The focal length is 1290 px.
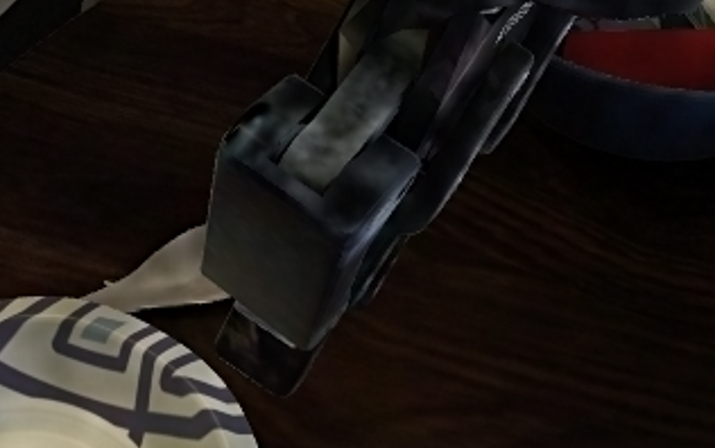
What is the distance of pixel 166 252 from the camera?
17.79 inches

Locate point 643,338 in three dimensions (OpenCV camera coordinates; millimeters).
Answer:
(97, 39, 438)

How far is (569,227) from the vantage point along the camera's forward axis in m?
0.470

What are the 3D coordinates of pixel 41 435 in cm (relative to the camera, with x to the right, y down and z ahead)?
(-10.0, 6.7, 40.8)

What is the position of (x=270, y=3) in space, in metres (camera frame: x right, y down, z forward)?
(-0.037, -0.093, 0.549)

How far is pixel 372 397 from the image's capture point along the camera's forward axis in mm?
421

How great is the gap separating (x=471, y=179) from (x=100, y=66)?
158 millimetres

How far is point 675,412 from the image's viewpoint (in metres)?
0.419

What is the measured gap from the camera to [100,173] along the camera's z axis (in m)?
0.484

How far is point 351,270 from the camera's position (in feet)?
0.740

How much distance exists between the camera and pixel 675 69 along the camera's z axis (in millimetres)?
454

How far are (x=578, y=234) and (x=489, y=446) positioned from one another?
0.096 meters

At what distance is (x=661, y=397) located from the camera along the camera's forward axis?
0.423 meters

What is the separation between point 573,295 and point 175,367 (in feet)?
0.484

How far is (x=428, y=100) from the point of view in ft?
0.718

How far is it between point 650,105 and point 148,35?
21.4 centimetres

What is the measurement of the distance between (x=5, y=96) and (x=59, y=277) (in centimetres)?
9.7
